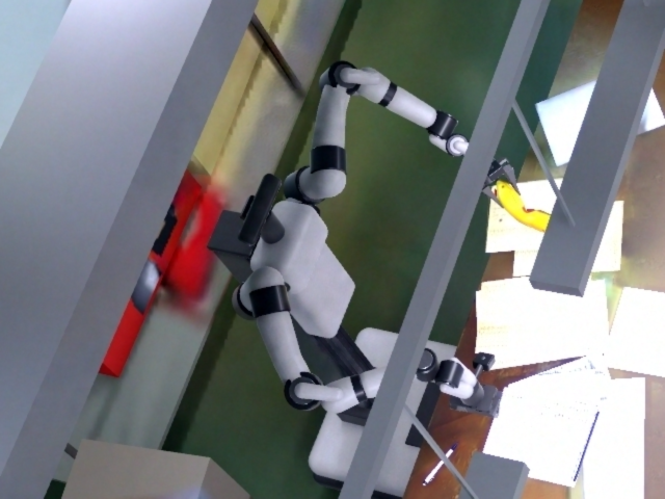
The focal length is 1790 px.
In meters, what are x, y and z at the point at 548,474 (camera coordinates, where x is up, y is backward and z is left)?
(-0.528, -4.193, -0.506)

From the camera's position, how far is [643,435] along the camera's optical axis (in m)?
4.16

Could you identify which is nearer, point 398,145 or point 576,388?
point 576,388

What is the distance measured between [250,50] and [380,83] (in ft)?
5.40

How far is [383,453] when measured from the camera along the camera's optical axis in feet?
9.88

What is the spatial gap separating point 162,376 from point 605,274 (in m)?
1.66

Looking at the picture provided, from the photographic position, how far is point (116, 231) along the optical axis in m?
3.40

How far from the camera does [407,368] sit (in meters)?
3.05

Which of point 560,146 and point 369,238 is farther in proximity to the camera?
point 369,238

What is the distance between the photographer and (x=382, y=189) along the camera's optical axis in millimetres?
5784

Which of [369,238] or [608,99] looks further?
[369,238]

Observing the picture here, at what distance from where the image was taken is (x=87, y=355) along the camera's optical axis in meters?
3.38

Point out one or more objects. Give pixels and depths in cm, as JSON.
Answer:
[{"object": "white printed sheet", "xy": [569, 382], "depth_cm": 429.0}]

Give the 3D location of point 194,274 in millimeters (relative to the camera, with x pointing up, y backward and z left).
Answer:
(-81, -5649, 435)

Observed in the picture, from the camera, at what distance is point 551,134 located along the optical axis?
182.97 inches

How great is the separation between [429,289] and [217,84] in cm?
77.8

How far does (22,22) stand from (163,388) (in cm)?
118.8

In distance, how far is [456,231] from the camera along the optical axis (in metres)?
3.15
